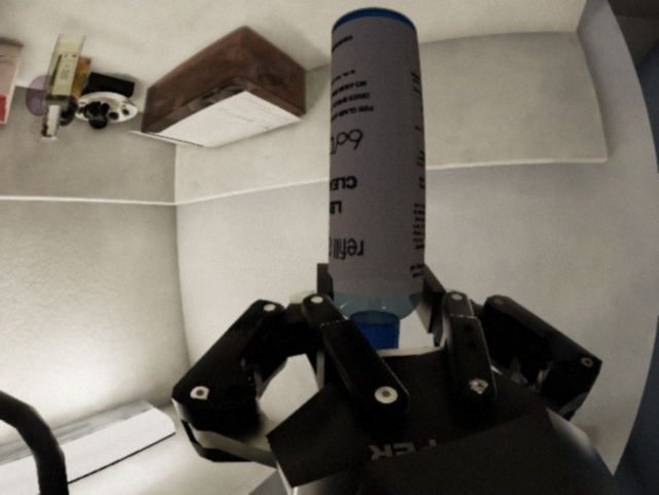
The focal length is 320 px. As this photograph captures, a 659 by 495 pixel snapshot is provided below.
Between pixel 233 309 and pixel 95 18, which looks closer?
pixel 95 18

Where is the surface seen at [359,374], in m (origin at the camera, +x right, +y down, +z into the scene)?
(0.008, 0.033, 0.078)

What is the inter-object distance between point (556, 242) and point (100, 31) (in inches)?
20.80

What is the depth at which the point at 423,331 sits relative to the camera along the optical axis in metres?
0.348

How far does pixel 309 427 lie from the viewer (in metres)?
0.070

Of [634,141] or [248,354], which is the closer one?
[248,354]

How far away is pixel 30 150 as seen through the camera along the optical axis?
0.274 meters

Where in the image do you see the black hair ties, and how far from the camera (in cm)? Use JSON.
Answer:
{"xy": [97, 108], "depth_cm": 30.2}

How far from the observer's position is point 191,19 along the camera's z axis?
0.238 meters

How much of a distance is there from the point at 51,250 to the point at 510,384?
512 millimetres

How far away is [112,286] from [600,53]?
0.748 metres

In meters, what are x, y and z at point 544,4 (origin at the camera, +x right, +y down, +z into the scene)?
(0.212, -0.239, 0.196)

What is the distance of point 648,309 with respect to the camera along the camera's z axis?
0.726 feet

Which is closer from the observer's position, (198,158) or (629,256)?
(629,256)

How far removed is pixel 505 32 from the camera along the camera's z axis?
261 millimetres

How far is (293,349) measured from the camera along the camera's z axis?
0.119 metres

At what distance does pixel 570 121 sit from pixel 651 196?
130 millimetres

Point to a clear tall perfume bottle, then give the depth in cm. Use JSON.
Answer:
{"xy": [61, 86], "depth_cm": 20.1}

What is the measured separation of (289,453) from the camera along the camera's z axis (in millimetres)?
62
